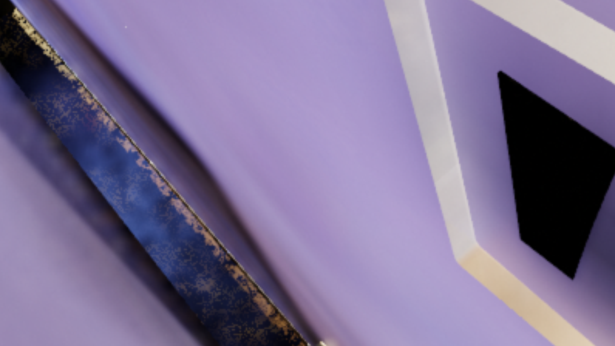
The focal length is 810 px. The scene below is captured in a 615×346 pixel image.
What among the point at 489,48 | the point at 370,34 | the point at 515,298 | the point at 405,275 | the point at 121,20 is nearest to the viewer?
the point at 489,48

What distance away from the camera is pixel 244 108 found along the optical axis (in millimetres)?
434

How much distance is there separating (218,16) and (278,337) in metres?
1.205

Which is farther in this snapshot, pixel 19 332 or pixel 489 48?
pixel 19 332

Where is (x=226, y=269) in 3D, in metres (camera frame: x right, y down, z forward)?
(-0.159, 0.191, 1.612)

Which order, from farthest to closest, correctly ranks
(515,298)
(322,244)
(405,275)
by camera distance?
(322,244) → (405,275) → (515,298)

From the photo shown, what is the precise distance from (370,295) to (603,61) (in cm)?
38.5

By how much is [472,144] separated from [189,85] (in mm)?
367

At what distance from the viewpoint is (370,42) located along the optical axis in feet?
0.714

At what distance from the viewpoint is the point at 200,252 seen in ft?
5.424

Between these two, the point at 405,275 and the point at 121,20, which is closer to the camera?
the point at 405,275

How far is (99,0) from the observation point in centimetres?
64.6

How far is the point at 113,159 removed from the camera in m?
1.867

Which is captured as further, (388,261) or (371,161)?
(388,261)

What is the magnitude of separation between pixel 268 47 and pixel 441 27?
0.468 feet

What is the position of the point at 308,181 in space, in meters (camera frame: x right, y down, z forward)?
(0.001, 0.004, 0.419)

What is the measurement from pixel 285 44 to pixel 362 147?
0.149ft

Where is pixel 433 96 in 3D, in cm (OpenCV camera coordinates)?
(3.1, -1.9, 19.6)

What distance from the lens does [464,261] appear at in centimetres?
25.0

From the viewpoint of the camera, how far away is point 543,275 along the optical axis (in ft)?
0.725

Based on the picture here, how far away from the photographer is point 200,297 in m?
1.591

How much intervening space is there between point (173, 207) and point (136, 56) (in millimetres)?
1077

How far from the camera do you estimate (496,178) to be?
0.669 ft
